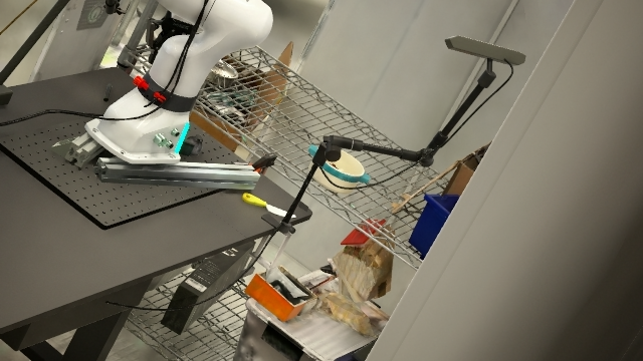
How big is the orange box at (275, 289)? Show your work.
Physical size ≈ 14.7 cm
Opposite edges: (256, 272), (300, 311)
Size in the image = √((300 − 256)² + (311 − 272)²) = 59 px
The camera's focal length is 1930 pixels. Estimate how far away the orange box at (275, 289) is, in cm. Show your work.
Distance = focal length × physical size ÷ size in the image = 1930 × 14.7 ÷ 59 = 480.9 cm
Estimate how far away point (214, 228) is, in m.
4.003
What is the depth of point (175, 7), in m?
3.901
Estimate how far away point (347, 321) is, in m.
4.923
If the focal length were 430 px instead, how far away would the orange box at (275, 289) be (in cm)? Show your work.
Distance = focal length × physical size ÷ size in the image = 430 × 14.7 ÷ 59 = 107.1 cm
